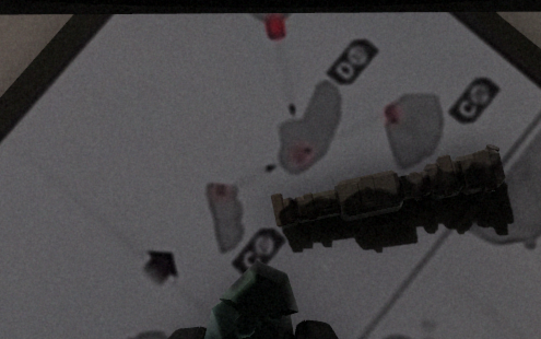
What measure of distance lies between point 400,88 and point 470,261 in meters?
0.038

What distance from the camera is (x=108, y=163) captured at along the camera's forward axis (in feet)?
0.460

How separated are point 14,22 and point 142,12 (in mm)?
140

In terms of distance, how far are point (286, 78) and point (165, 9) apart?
0.411ft

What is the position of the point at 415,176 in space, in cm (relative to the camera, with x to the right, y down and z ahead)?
(2.8, 0.1, 13.1)

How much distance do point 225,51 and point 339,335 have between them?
62mm

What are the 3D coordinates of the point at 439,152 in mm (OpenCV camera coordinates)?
(35, -3, 141)

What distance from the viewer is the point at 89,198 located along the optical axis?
0.458 ft

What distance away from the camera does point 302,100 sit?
5.58 inches

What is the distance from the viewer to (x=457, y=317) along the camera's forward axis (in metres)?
0.138

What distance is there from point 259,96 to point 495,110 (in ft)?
0.161

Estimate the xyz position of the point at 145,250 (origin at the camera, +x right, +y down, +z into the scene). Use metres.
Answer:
(-0.025, 0.016, 0.139)

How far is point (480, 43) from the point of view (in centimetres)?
14.3

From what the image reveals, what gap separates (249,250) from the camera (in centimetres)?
13.9

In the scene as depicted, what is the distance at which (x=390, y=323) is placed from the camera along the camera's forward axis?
0.451ft

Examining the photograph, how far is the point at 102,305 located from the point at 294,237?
0.134ft

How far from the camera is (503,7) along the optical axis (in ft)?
0.058

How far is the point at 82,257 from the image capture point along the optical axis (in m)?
0.138
